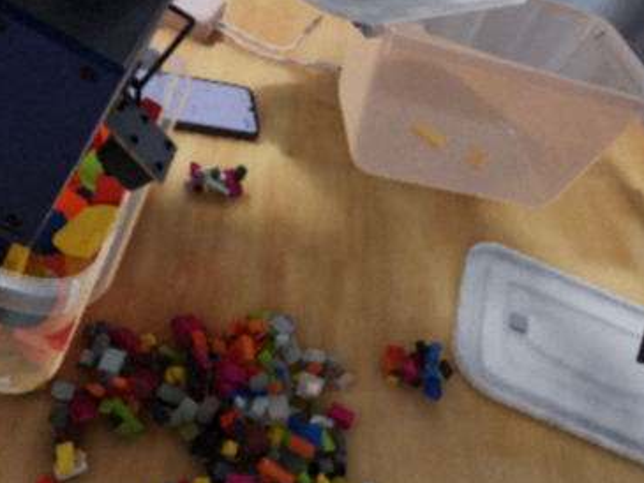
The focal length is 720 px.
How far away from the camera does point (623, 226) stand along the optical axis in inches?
31.57

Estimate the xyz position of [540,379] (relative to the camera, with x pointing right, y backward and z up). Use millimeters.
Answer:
(173, -580, -109)

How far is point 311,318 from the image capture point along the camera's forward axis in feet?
1.818

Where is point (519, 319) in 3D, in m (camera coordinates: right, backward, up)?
(0.168, -0.620, -0.066)

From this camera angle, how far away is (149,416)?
1.490 feet

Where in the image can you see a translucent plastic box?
(528,89)

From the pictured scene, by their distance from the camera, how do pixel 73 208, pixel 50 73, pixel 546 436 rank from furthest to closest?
pixel 546 436 → pixel 73 208 → pixel 50 73

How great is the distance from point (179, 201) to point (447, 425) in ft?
0.894

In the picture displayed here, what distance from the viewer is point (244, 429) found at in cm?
44.2

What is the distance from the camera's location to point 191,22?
0.283 meters

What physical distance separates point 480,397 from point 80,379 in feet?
0.946

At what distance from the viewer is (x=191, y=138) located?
0.658 metres

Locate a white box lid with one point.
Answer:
(505, 349)

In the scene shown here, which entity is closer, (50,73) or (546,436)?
(50,73)

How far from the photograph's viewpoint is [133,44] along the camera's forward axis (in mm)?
215

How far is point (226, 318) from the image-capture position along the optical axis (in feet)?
1.730

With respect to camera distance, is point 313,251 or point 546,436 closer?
point 546,436

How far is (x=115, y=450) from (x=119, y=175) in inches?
7.70

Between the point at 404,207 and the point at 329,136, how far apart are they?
0.112 meters
